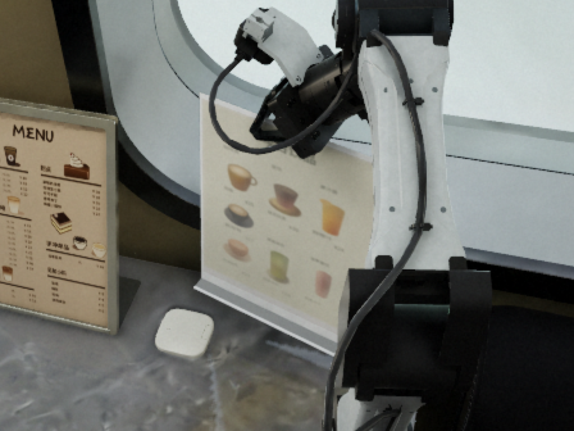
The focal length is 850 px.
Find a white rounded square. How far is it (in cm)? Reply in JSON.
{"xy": [169, 338], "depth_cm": 109.3}
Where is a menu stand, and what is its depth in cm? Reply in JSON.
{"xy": [39, 198], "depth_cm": 106.3}
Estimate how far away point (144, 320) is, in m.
1.128
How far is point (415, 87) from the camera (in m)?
0.609
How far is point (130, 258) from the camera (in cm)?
120.6
